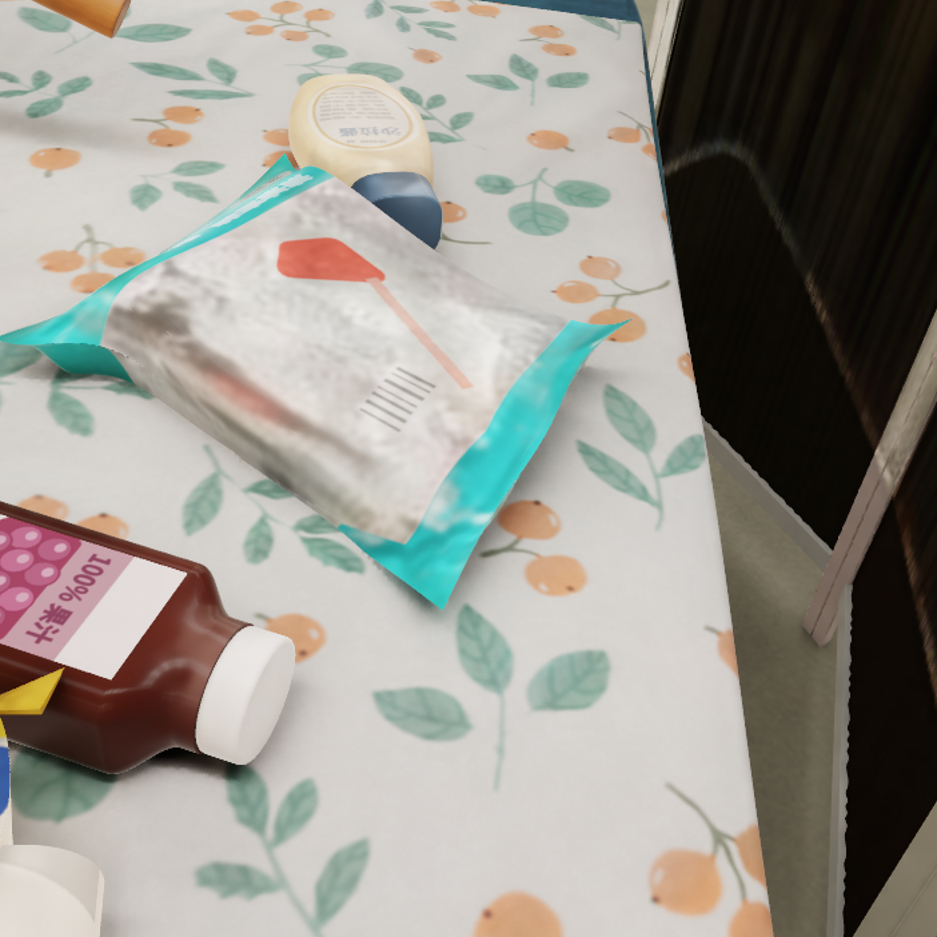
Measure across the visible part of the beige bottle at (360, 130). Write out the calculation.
True span ≈ 7.3 cm
Edges: (288, 128), (427, 132)
Apparent span = sqrt((427 - 288)^2 + (132 - 128)^2) = 139 px
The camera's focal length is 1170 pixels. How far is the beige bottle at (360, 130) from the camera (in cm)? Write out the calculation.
Distance = focal length * true span / apparent span = 1170 * 7.3 / 139 = 61.4 cm
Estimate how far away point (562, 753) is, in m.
0.38
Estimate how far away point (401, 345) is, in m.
0.48
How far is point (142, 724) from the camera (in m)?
0.34
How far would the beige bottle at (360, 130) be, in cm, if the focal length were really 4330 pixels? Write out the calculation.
Distance = focal length * true span / apparent span = 4330 * 7.3 / 139 = 227.4 cm
